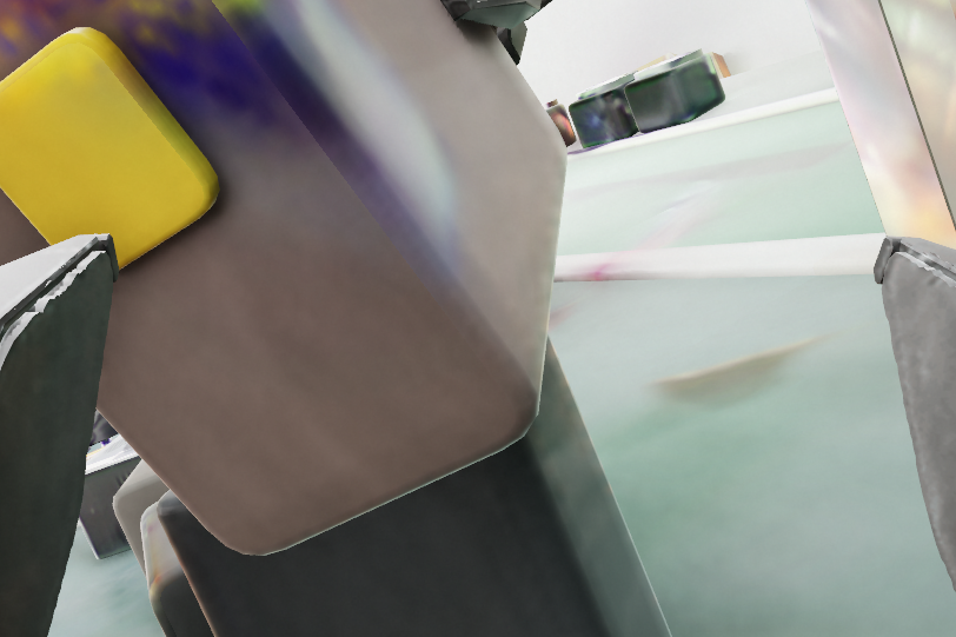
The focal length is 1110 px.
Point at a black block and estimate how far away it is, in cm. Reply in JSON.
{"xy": [675, 104], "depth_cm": 144.6}
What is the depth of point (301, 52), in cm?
12.9
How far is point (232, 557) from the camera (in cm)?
24.0
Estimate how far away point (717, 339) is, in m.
0.511
